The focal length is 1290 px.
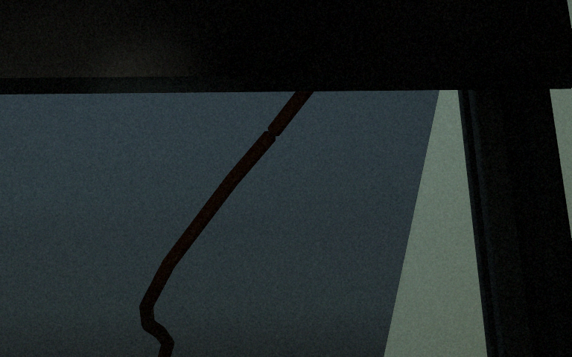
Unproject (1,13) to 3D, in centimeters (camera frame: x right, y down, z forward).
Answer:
(-7.2, -4.2, 32.4)

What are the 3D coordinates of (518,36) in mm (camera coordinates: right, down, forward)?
(59, -36, 329)

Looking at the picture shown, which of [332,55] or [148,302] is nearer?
[332,55]

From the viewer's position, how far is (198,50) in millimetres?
322

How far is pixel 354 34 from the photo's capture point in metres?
0.326

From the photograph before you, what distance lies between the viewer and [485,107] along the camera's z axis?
0.328 m

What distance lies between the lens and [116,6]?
32.7 cm

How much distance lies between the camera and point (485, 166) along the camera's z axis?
321 millimetres

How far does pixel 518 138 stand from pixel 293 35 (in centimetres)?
6.3

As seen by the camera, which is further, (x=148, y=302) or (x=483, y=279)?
(x=148, y=302)

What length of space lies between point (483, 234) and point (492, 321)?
0.92 inches

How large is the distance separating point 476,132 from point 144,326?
0.433 ft

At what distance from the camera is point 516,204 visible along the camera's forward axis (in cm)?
32.3

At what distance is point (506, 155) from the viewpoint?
12.68 inches

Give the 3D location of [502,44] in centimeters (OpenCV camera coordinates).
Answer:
(5.5, -3.4, 32.7)

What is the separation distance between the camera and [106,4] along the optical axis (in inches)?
12.87

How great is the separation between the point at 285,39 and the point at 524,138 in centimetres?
6.6

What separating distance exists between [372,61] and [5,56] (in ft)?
0.299

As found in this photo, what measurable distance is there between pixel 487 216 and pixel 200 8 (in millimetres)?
89

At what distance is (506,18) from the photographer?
0.331m
